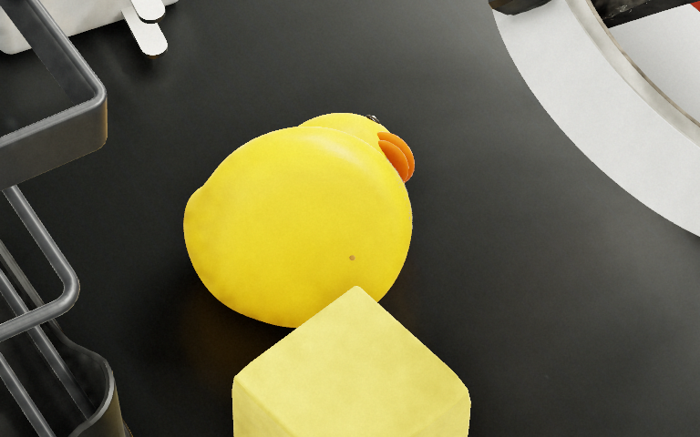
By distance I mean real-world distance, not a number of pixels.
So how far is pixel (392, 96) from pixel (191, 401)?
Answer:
9.7 cm
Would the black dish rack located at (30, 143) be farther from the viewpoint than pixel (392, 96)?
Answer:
No
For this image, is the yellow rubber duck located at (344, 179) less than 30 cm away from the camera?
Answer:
No
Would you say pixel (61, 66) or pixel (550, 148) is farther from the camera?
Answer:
Pixel (550, 148)
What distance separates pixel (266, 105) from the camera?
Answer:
62.9 cm
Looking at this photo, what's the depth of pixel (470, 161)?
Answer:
61.9 cm
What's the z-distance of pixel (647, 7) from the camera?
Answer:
53.0 cm
